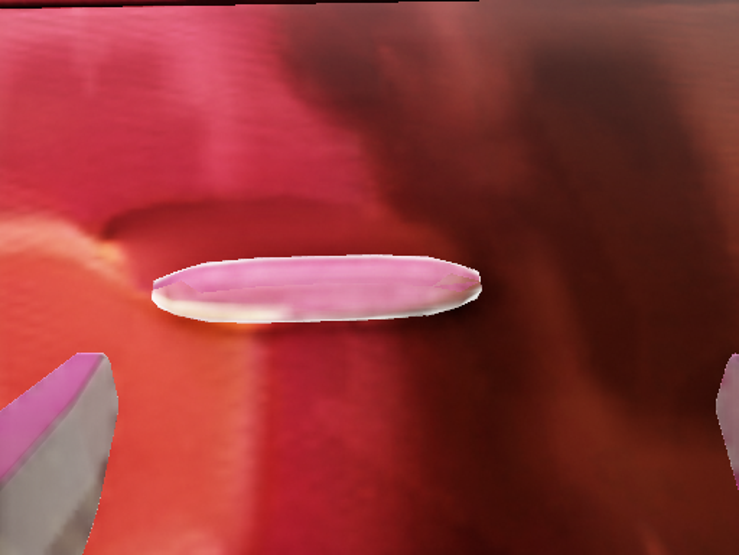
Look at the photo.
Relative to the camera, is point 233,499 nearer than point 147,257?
Yep.
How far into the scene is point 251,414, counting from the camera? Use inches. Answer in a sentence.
The estimated depth of point 251,414 from the camera is 7.4 inches.
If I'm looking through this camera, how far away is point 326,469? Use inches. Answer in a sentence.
Point 326,469 has a depth from the camera of 7.1 inches.
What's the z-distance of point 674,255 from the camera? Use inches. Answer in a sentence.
The estimated depth of point 674,255 from the camera is 8.5 inches.
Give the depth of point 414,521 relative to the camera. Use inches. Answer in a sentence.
Point 414,521 appears at a camera distance of 6.9 inches.
